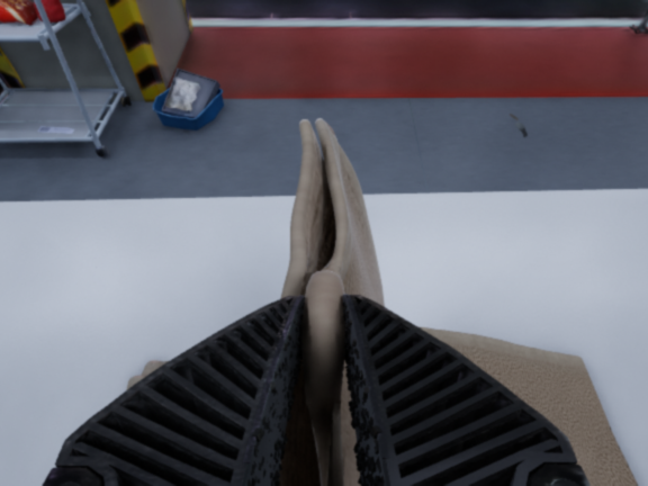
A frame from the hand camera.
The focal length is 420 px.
The camera is separated from the spot at (284,123) by 1.96m.
The blue bin located at (192,125) is at a depth of 1.90m.
Judging by eye, the rack located at (82,106) is 1.66m from the camera.
Out of the spot at (156,207) and the spot at (575,336), the one further from the camera is the spot at (156,207).
A straight line from the spot at (284,123) to the rack located at (82,106) would be 0.81m long.
In this image, the depth of the spot at (266,171) is roughly 1.74m.
Of the spot at (108,167) and the spot at (54,214), the lower depth value goes to the spot at (54,214).
